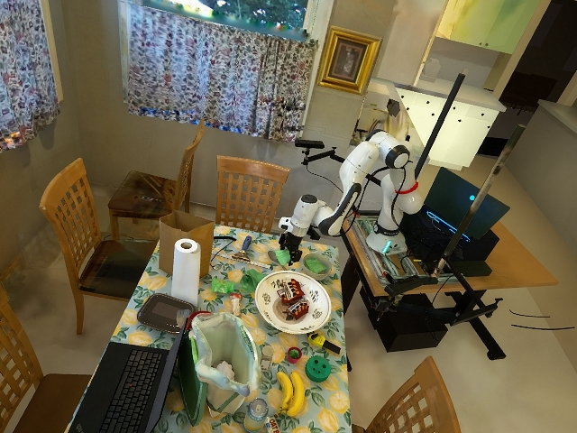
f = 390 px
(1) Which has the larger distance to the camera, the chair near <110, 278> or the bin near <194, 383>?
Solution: the chair
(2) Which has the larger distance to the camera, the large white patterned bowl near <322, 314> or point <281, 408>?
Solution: the large white patterned bowl near <322, 314>
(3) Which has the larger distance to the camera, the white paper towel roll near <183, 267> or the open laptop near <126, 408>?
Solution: the white paper towel roll
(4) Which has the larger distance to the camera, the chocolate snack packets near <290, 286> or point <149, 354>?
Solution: the chocolate snack packets near <290, 286>
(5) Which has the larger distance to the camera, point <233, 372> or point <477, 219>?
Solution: point <477, 219>
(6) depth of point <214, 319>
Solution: 129 cm
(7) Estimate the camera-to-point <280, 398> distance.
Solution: 137 cm
